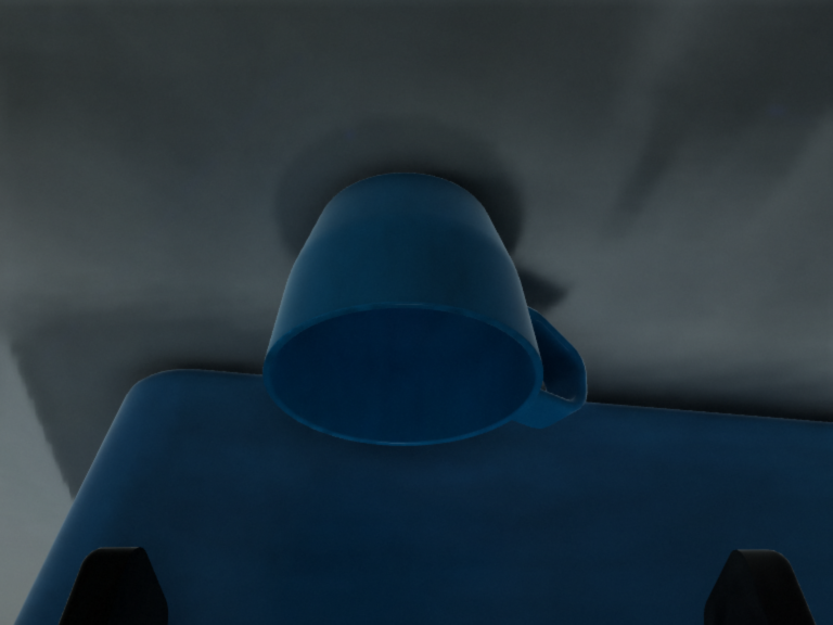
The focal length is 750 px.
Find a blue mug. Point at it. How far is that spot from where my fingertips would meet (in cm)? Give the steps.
Where the fingertips would meet: at (433, 504), depth ≈ 12.2 cm
Blue mug: at (436, 349), depth ≈ 18.1 cm
Ahead = object depth − fingertip depth = 18.1 − 12.2 = 5.9 cm
Right of the fingertips ≈ 0.2 cm
Down from the fingertips ≈ -2.2 cm
Total distance = √(ahead² + right² + down²) = √(5.9² + 0.2² + (-2.2)²) = 6.3 cm
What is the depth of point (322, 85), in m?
0.140
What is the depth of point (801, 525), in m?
0.215
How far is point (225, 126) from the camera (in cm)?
14.7
